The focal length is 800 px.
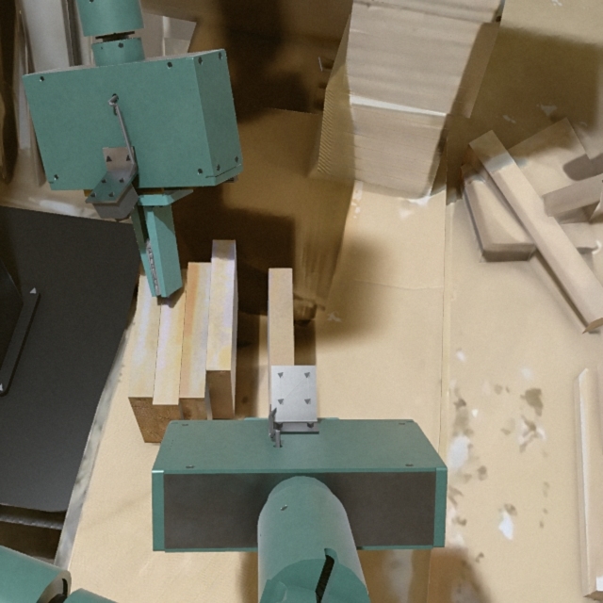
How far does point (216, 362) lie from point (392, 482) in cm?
24.8

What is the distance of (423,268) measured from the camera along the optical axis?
0.80 meters

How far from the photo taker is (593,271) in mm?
830

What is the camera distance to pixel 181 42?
2021 mm

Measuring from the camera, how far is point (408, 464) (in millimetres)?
414

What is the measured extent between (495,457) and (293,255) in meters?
0.27

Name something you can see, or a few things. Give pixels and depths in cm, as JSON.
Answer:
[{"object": "flat offcut", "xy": [483, 203], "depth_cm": 85.2}, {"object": "rectangular block", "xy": [278, 302], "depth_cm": 65.4}, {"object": "wooden offcuts", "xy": [584, 310], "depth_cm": 79.0}]

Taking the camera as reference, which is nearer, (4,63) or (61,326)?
(61,326)

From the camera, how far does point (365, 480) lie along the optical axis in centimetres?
40.7

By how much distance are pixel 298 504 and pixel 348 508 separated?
0.06m

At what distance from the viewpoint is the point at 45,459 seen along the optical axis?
1.10 m

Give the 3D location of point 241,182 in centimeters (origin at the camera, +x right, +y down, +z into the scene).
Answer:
(-6.3, -12.5, 84.1)

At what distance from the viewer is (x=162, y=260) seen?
2.030 ft

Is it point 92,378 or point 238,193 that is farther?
point 92,378

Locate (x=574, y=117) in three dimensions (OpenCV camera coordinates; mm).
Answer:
(324, -219, 954)

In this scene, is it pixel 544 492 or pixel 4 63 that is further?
pixel 4 63

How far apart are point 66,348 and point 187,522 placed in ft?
2.72

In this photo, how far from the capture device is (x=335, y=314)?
770 mm
